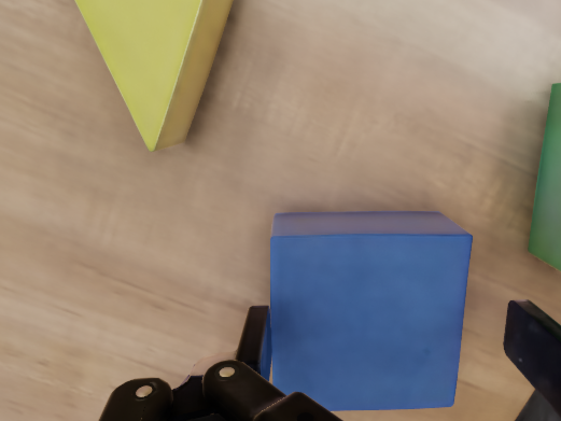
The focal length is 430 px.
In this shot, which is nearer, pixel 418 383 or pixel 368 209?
pixel 418 383

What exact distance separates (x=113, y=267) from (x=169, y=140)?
0.073 meters

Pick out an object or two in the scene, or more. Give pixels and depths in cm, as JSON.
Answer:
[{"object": "blue block", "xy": [356, 324], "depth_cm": 15.9}]

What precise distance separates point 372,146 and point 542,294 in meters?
0.111

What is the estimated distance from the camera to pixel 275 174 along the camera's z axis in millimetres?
186

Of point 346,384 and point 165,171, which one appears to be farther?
point 165,171

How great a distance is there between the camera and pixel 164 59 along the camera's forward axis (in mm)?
139

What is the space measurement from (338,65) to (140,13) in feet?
0.251

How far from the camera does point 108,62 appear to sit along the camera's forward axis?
0.141 m

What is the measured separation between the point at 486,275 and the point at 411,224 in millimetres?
60

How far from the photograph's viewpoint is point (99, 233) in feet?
0.637

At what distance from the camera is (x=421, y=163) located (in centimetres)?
18.3

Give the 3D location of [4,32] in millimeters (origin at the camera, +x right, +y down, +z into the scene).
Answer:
(-106, -68, 176)

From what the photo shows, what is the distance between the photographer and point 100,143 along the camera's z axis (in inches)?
7.28

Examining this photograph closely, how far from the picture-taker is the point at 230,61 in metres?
0.176

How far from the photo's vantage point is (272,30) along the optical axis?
173 mm

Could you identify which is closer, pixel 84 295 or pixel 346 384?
pixel 346 384

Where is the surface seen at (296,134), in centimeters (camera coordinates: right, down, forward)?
(0.7, -3.2, 18.2)
